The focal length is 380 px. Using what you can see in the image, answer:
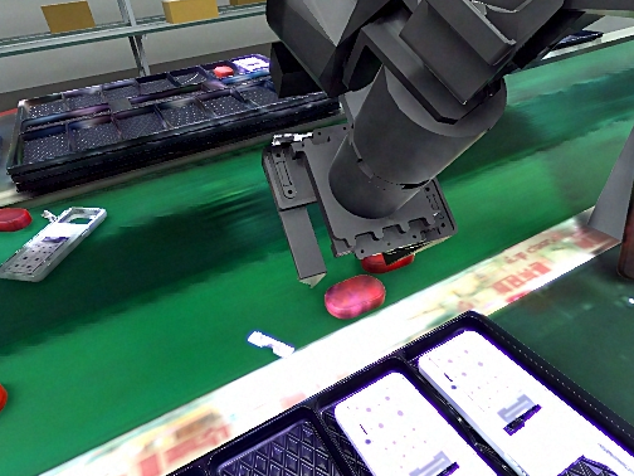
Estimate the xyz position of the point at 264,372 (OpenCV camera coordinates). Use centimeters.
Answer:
(-4.4, 10.9, 30.5)

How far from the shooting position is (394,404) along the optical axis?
0.268m

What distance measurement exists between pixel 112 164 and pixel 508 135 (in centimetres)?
64.1

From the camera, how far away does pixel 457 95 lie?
139 mm

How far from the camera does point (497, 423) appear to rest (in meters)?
0.257

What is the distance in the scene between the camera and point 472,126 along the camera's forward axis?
6.64 inches

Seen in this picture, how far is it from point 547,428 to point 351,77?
248 mm

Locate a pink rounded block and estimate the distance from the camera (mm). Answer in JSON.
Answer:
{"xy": [362, 300], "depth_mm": 349}

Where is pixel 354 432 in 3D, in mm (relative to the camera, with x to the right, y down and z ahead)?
(23, 129, 254)

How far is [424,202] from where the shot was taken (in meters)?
0.274

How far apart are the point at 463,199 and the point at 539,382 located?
0.867 feet

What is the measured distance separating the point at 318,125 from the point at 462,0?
2.023ft

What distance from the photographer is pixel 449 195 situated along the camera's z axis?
0.512m

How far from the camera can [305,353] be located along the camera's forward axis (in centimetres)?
31.9

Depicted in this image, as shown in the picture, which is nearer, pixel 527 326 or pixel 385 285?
pixel 527 326

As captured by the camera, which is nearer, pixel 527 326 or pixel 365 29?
pixel 365 29

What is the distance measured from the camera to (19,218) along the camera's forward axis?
47.5 cm

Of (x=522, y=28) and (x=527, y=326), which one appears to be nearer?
(x=522, y=28)
